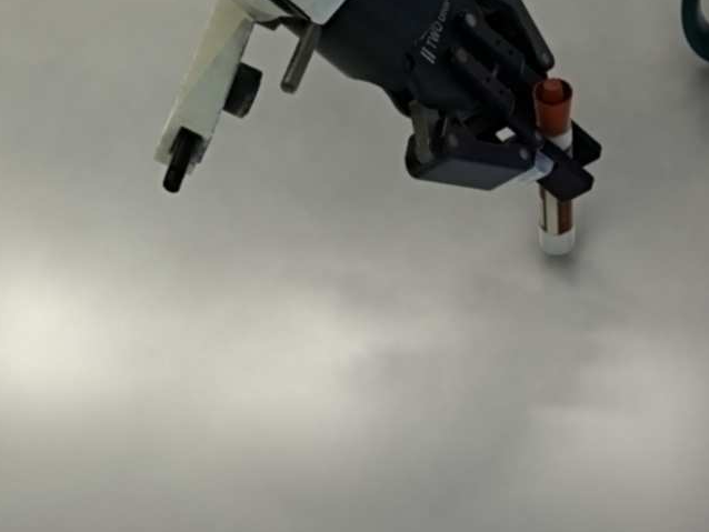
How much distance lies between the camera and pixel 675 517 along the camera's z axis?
88.9 centimetres

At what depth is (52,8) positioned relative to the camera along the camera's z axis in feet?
3.844

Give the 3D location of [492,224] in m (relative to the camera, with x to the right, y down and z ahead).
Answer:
(0.074, -0.022, 1.018)

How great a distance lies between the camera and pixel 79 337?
99.7 cm

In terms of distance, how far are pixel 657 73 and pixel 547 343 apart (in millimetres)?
202

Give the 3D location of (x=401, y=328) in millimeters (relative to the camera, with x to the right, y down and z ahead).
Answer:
(24, 32, 978)

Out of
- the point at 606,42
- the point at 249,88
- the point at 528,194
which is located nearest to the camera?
the point at 249,88

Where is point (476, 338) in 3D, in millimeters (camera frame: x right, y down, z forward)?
(62, 37, 969)

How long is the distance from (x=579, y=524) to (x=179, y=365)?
0.225 m

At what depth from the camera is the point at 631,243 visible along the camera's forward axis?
99.9cm

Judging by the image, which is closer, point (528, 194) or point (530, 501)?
point (530, 501)

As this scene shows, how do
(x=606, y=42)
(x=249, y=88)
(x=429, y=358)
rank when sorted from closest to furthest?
(x=249, y=88)
(x=429, y=358)
(x=606, y=42)

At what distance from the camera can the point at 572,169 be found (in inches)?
36.43

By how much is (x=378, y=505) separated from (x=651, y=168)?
256 mm

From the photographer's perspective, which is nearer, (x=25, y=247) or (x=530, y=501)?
(x=530, y=501)

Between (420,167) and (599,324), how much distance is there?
0.153m

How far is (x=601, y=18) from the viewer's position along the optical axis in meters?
1.113

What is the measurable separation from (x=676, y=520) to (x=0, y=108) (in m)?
0.477

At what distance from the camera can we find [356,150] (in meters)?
1.064

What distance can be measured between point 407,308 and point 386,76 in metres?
0.159

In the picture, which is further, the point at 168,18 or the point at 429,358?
the point at 168,18

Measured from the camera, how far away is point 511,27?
938mm

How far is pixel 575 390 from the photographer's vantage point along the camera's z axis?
942 mm
